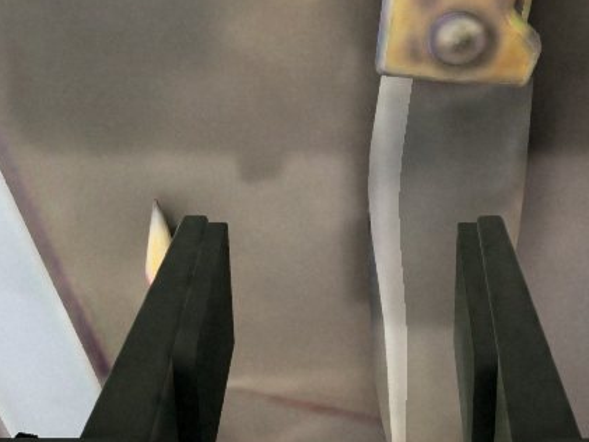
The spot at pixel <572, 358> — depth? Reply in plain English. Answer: About 270 mm from the camera.
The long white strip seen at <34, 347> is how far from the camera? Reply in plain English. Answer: I'd say 270 mm.
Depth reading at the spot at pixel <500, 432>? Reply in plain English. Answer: Around 161 mm.
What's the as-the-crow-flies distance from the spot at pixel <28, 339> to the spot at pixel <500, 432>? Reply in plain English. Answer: Straight line: 135 mm.
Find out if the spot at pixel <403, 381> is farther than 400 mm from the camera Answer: no
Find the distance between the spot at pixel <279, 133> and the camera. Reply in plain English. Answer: About 243 mm.
